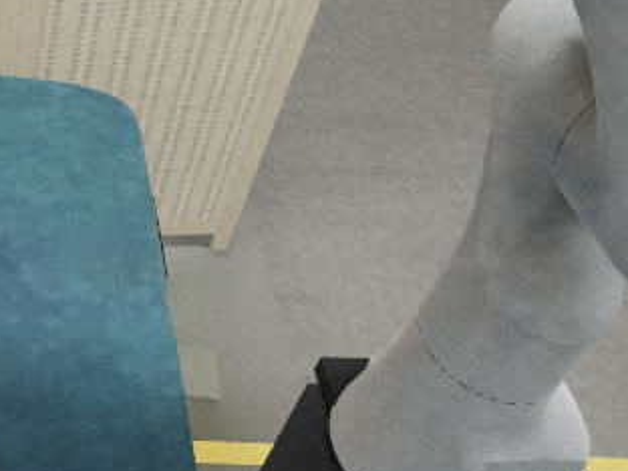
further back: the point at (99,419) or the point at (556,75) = The point at (99,419).
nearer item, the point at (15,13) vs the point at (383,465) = The point at (383,465).
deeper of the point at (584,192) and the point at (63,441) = The point at (63,441).
